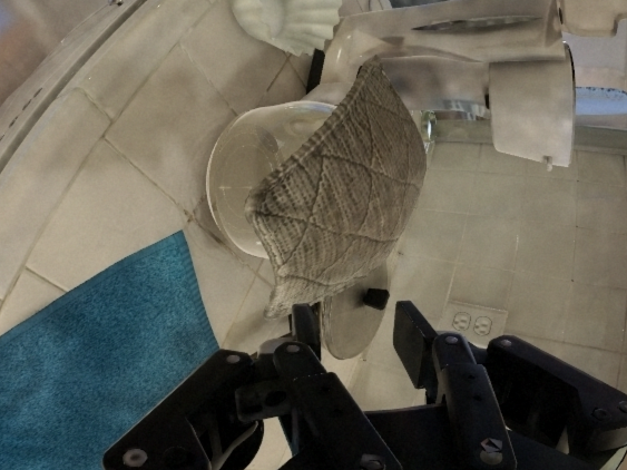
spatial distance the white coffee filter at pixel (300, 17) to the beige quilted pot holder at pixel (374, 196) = 259 millimetres
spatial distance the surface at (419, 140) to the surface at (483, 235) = 457 millimetres
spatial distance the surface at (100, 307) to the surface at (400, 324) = 231 millimetres
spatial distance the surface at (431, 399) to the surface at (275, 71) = 384 millimetres
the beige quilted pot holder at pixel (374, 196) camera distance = 289 millimetres
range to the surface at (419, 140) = 337 millimetres
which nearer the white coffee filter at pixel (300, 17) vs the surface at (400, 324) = the surface at (400, 324)
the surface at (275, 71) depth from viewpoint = 413 millimetres
